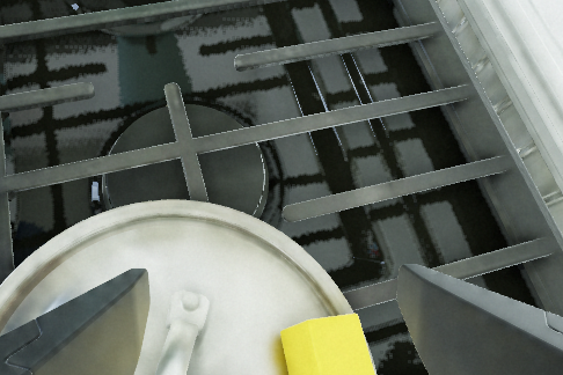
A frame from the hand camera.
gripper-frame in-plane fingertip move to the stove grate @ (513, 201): Right by 6.0 inches, then down by 0.8 inches.
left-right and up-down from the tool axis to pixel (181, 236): Left by 1.5 inches, then down by 1.2 inches.
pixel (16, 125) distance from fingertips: 10.4 inches.
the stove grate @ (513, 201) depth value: 9.9 inches.
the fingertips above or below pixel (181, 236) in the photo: Below.
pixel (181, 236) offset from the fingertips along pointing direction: 4.3 inches.
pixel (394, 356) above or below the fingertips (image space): Below.
